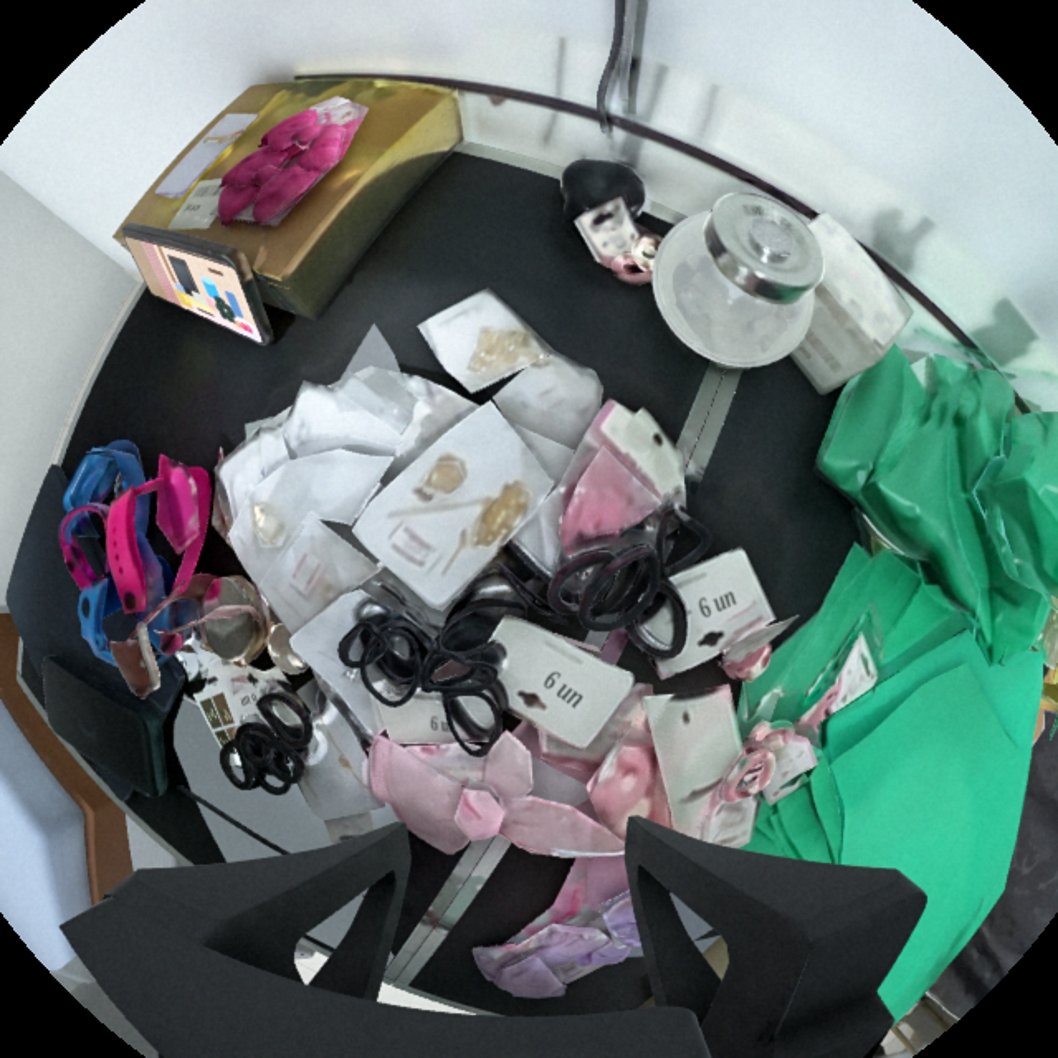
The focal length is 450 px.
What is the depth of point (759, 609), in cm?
19.4
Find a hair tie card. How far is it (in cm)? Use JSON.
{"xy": [582, 705], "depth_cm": 18.3}
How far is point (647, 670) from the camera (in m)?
0.225
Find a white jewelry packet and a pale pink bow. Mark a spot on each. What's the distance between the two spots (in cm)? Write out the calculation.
White jewelry packet: at (462, 486), depth ≈ 20.1 cm
Pale pink bow: at (528, 805), depth ≈ 17.8 cm
Difference across the image ≈ 14.8 cm
Depth difference = 20.1 - 17.8 = 2.3 cm
Distance = √(difference across the image² + depth difference²) = √(14.8² + 2.3²) = 15.0 cm
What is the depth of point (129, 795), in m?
0.207
